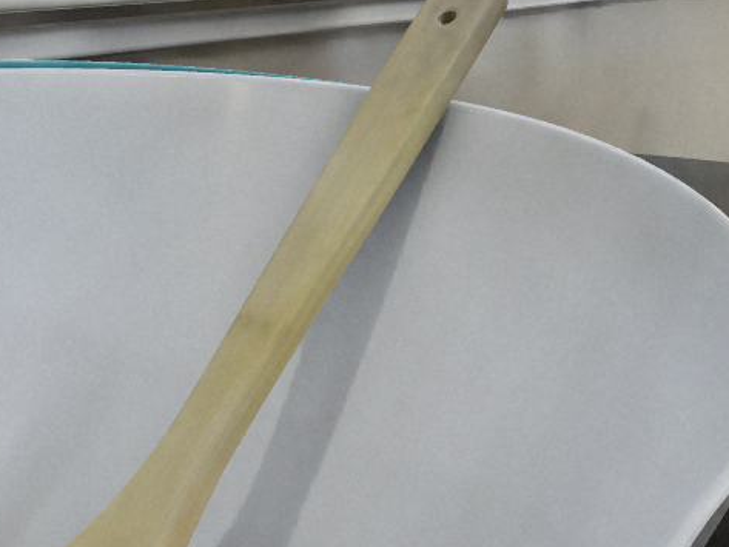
How much distance separates the camera from the surface at [215, 447]?

26.6 centimetres.

How much distance separates the camera from the surface at [10, 543]?

33.7 centimetres.

How much distance separates the camera from the surface at [455, 367]?

31.2 centimetres.

How much distance separates the camera from the surface at [204, 222]?

35.5 centimetres.

How much distance separates the camera from the surface at [426, 533]?

30.9 centimetres.

How much distance separates the camera from the surface at [547, 201]?

28.8 centimetres.

